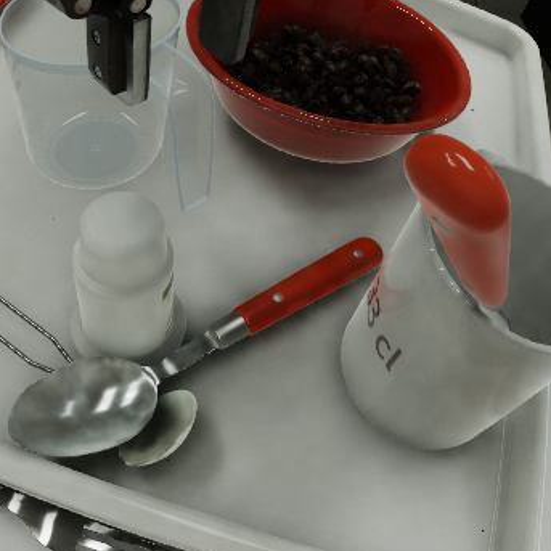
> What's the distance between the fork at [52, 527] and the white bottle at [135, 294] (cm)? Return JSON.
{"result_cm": 9.5}
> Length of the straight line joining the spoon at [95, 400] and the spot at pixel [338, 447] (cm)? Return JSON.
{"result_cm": 10.1}
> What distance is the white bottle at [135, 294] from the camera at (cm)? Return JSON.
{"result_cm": 19.7}
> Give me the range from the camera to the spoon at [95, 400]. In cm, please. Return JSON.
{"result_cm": 22.0}
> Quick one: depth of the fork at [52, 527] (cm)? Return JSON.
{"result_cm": 19.6}
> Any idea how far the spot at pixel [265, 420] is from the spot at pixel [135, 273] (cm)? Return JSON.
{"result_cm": 8.5}
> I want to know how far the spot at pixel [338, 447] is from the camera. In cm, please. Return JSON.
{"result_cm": 23.3}
